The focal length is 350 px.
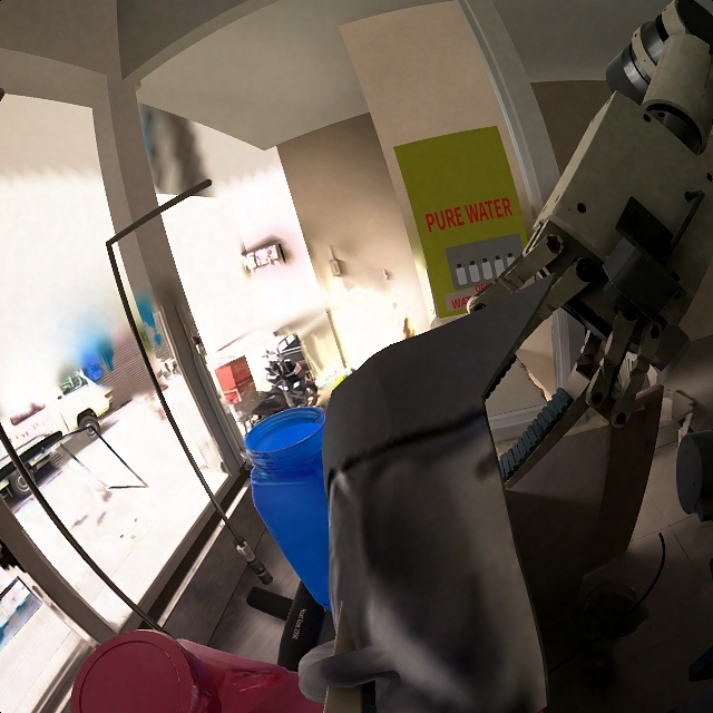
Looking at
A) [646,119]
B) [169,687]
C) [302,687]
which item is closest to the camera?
[302,687]

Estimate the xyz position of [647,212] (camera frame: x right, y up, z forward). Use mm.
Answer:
(125, 62, 103)

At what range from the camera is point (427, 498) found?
0.08 meters

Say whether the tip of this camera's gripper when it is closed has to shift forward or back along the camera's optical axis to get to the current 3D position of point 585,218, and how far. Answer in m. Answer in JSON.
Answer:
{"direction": "forward", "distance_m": 0.027}

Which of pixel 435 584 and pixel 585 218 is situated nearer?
pixel 435 584

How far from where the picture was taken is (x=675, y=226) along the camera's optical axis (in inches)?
3.96

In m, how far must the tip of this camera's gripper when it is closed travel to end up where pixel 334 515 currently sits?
0.03

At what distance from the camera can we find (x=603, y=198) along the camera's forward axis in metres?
0.11

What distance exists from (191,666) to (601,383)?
0.29 metres

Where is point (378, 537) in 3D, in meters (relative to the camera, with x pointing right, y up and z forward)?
(0.005, -0.045, 0.079)

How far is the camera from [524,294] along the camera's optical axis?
0.08 meters

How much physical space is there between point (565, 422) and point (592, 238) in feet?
0.28

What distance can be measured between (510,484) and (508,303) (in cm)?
10.9

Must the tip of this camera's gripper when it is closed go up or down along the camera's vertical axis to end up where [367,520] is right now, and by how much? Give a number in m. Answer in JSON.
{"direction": "up", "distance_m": 0.029}

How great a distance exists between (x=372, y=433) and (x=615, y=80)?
0.33 metres

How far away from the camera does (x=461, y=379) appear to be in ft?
0.30

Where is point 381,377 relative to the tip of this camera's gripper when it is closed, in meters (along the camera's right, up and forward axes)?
(-0.001, 0.067, 0.023)

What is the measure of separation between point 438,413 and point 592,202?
0.369 ft

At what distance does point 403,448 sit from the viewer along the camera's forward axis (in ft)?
0.30

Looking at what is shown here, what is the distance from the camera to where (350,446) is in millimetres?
112

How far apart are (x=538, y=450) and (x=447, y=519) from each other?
10.4 centimetres

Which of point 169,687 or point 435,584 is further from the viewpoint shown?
point 169,687

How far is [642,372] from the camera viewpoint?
124 mm

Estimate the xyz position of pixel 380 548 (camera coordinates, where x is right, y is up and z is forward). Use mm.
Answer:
(6, -46, 75)

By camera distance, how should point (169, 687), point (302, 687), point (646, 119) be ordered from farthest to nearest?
point (169, 687)
point (646, 119)
point (302, 687)

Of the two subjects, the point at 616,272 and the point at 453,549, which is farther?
the point at 616,272

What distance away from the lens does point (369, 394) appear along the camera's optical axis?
11.4 cm
